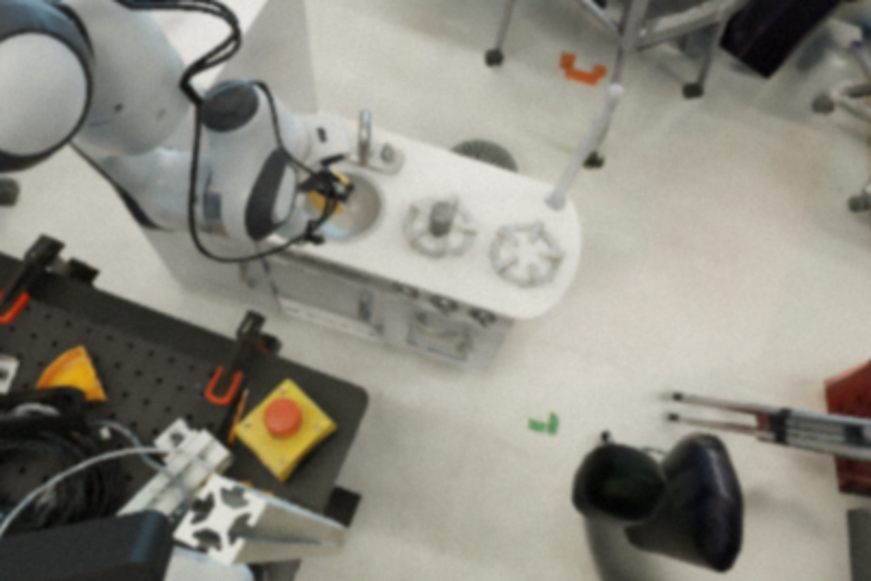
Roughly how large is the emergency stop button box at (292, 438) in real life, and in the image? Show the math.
Physical span ≈ 8.1 cm
Endpoints: (260, 405), (311, 457)
Span in pixels = √((311 - 260)² + (457 - 405)²) = 73 px
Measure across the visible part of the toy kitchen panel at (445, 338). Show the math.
Physical span ≈ 24.7 cm
Endpoints: (385, 320), (496, 355)
Span in pixels = √((496 - 385)² + (355 - 320)²) = 116 px
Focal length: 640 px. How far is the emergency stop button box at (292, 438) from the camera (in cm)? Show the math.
Depth = focal length · physical span / span in pixels = 640 · 8.1 / 73 = 71.0 cm
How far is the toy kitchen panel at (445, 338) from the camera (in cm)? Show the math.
Depth = focal length · physical span / span in pixels = 640 · 24.7 / 116 = 136.3 cm
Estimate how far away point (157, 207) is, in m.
0.71
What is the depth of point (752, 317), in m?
1.74
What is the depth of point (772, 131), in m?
2.09
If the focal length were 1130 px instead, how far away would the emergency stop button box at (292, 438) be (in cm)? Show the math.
Depth = focal length · physical span / span in pixels = 1130 · 8.1 / 73 = 125.4 cm
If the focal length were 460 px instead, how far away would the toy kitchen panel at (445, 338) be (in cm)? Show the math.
Depth = focal length · physical span / span in pixels = 460 · 24.7 / 116 = 97.9 cm
